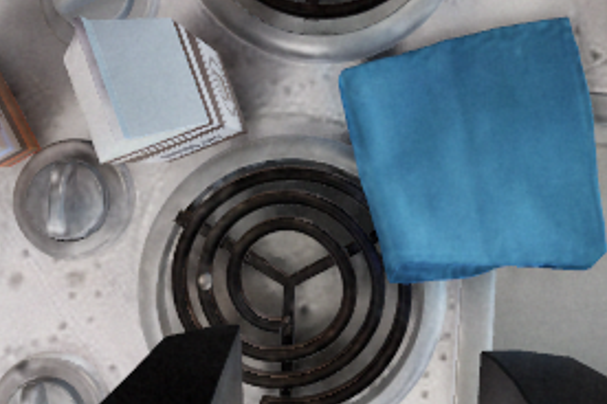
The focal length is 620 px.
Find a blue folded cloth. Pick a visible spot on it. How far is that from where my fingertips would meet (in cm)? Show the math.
Where the fingertips would meet: pixel (362, 389), depth ≈ 10.9 cm
Blue folded cloth: pixel (469, 196), depth ≈ 25.8 cm
Forward = object depth − fingertip depth = 25.8 − 10.9 = 14.9 cm
Right of the fingertips ≈ 4.9 cm
Down from the fingertips ≈ -1.7 cm
Total distance = √(forward² + right² + down²) = √(14.9² + 4.9² + (-1.7)²) = 15.8 cm
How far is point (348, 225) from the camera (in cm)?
25.7
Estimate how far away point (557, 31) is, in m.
0.272
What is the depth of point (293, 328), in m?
0.264
